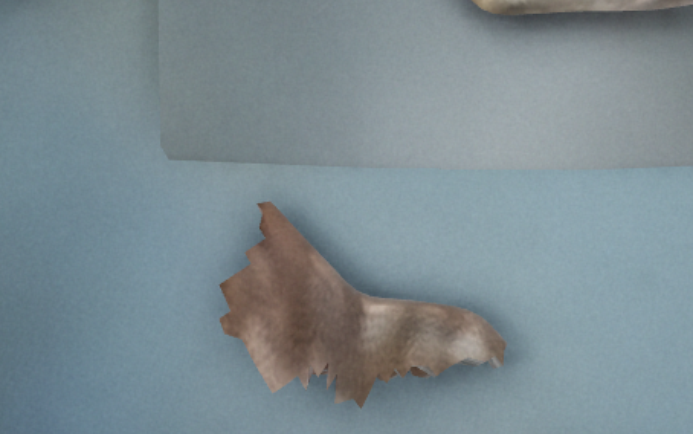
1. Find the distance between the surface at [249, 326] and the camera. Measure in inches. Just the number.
7.2
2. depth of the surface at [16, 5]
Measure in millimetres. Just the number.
226
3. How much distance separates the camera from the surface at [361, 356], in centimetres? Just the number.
18.6
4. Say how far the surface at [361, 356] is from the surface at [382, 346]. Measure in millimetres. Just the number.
8
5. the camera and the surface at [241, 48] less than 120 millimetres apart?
no
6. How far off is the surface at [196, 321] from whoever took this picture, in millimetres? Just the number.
215
